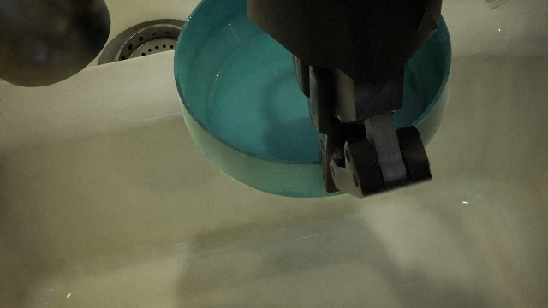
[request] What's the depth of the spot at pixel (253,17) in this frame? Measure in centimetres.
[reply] Approximately 32.5cm
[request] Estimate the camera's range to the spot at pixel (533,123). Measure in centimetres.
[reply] Approximately 62.8cm
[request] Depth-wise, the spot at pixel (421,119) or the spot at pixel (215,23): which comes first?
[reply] The spot at pixel (421,119)
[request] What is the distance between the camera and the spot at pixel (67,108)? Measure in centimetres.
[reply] Approximately 57.3cm
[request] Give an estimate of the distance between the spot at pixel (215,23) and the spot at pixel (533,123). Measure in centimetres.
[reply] Approximately 25.2cm
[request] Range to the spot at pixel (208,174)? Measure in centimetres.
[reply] Approximately 63.4cm
